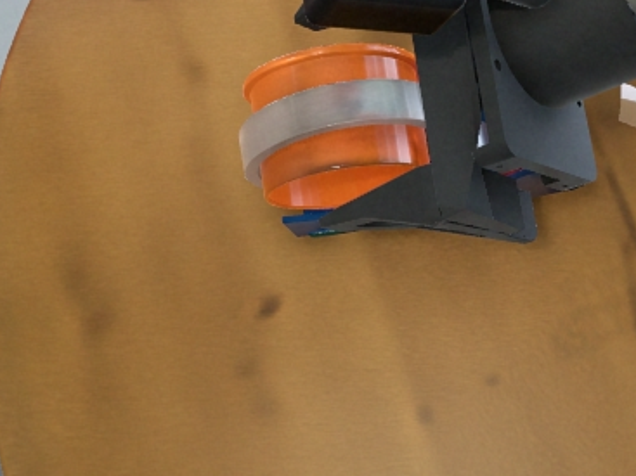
Checking: how far is the clear tape strip at <633, 113> from my camera right now?
[A] 0.800 metres
[B] 0.453 metres
B
Checking: how far is the spot at pixel <609, 47> from my camera right now?
[A] 0.157 metres
[B] 0.306 metres
B
Checking: how far is the spot at pixel <84, 238> from my camera right now?
[A] 1.622 metres
[B] 0.515 metres
[C] 0.914 metres
B
Checking: how far is the spot at pixel <66, 276> from my camera right now?
[A] 0.512 metres
[B] 0.250 metres
[C] 1.049 metres
[D] 2.149 metres
A
